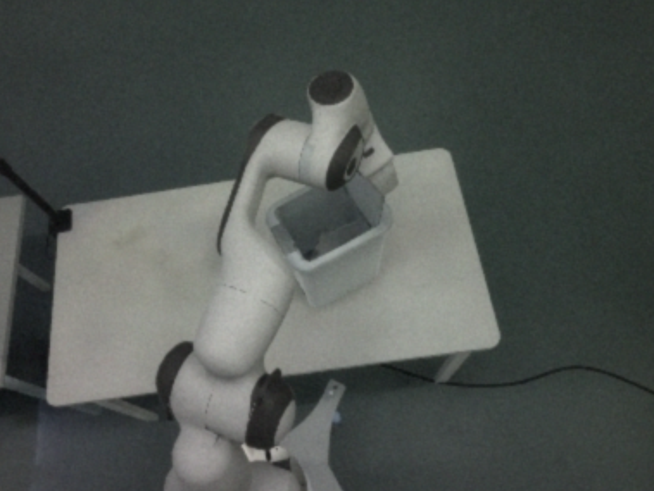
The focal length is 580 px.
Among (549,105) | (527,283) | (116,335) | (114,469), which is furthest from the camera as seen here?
(549,105)

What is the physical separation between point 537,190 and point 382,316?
4.199ft

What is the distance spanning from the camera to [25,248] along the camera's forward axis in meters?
2.507

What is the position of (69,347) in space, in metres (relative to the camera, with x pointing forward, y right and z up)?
(1.555, -0.706, -0.280)

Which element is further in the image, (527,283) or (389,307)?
(527,283)

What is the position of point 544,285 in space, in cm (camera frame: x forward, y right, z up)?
(235.2, 84.8, -15.4)

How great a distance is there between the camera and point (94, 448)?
217.1 centimetres

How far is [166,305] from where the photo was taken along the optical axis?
1.591 meters

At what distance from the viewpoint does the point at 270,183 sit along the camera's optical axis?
1.726 meters

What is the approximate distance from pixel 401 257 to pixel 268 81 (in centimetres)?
153.1

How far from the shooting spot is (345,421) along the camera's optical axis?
2.180m

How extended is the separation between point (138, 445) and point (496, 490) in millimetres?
1295

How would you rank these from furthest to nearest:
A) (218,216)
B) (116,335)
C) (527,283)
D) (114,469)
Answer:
(527,283) → (114,469) → (218,216) → (116,335)

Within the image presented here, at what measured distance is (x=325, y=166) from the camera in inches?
34.36

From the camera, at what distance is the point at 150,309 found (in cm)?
158.8

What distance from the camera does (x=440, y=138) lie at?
2.632 meters

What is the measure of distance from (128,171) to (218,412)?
6.782 ft

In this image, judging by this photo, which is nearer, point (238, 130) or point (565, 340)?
point (565, 340)

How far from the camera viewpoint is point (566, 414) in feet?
7.104

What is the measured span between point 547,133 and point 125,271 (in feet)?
6.306

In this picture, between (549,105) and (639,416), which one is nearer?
(639,416)

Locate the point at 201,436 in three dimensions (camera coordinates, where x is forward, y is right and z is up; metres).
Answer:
(0.846, -0.184, -0.279)

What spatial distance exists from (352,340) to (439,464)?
848 mm
